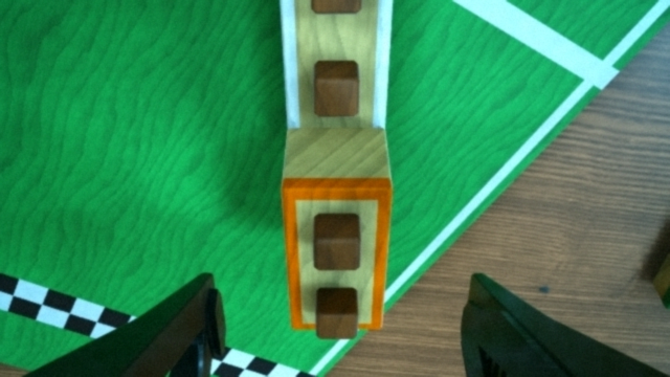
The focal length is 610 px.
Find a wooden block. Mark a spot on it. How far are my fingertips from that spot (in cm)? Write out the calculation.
Where the fingertips would meet: pixel (340, 293), depth ≈ 15.3 cm
Wooden block: pixel (345, 213), depth ≈ 17.5 cm
Ahead = object depth − fingertip depth = 17.5 − 15.3 = 2.2 cm
Right of the fingertips ≈ 0.2 cm
Down from the fingertips ≈ -1.9 cm
Distance = √(ahead² + right² + down²) = √(2.2² + 0.2² + (-1.9)²) = 2.9 cm
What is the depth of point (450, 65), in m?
0.20
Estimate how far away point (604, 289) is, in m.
0.28
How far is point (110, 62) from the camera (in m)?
0.20
